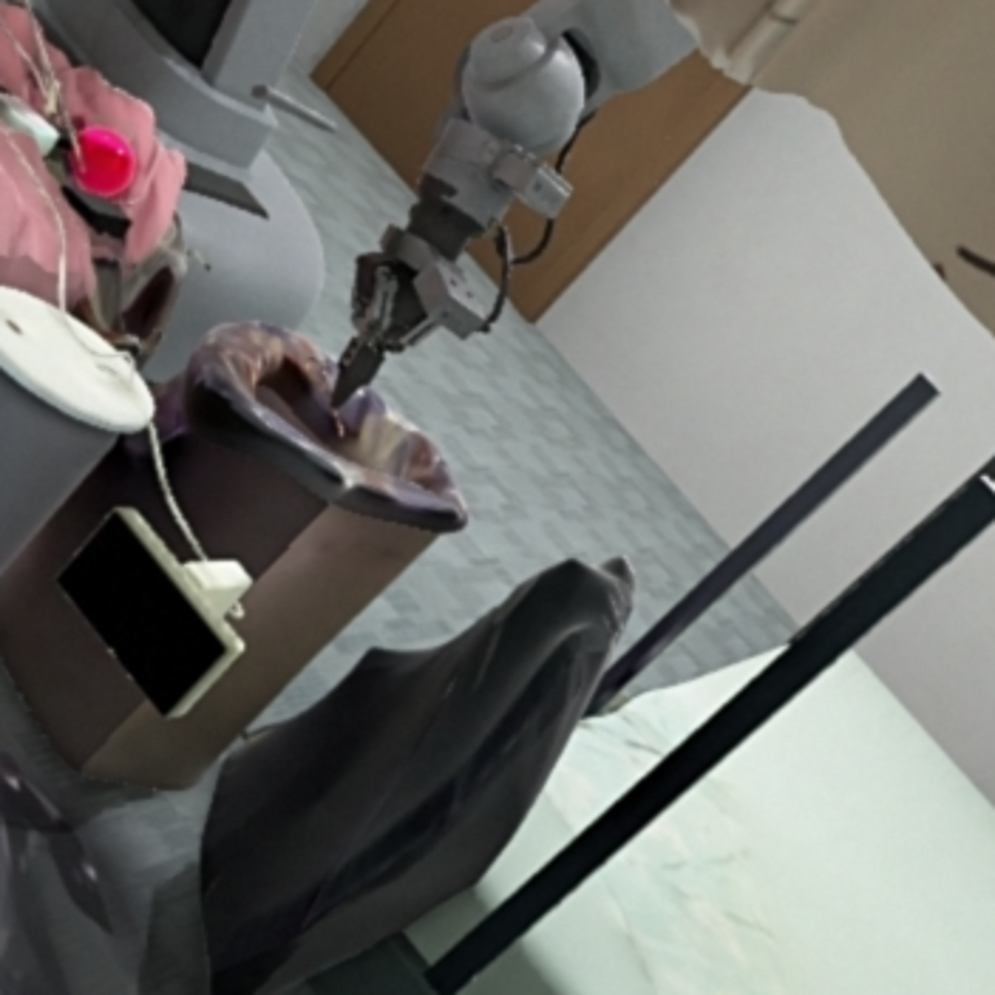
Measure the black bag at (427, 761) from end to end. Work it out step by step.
Actual size ≈ 39.7 cm
Edges: (201, 903), (617, 643)
Apparent size = √((617 - 201)² + (903 - 643)²) = 491 px
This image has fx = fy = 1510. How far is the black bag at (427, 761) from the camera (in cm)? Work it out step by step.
Depth = focal length · actual size / apparent size = 1510 · 39.7 / 491 = 122.1 cm
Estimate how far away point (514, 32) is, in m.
1.165
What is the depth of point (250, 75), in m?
1.683
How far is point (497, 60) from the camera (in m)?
1.158
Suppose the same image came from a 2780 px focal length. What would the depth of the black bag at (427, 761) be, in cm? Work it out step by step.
Depth = focal length · actual size / apparent size = 2780 · 39.7 / 491 = 224.8 cm
